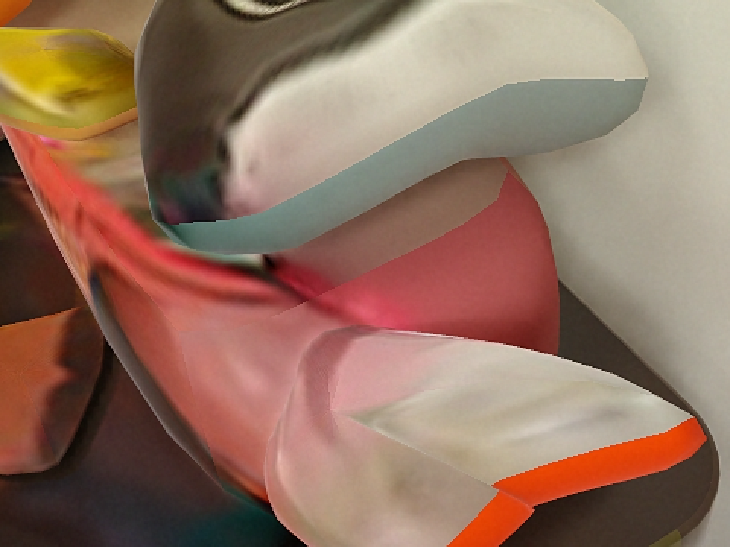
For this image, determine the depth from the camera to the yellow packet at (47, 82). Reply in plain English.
15.8 inches, roughly.
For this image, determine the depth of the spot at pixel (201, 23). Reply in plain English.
13.9 inches, roughly.
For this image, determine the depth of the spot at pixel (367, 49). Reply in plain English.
12.0 inches, roughly.
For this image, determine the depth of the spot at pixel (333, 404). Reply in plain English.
12.2 inches, roughly.
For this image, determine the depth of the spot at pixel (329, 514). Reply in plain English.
12.0 inches, roughly.
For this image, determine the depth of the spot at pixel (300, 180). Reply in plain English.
11.9 inches, roughly.
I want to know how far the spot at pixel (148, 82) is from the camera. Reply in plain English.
Its depth is about 14.1 inches.
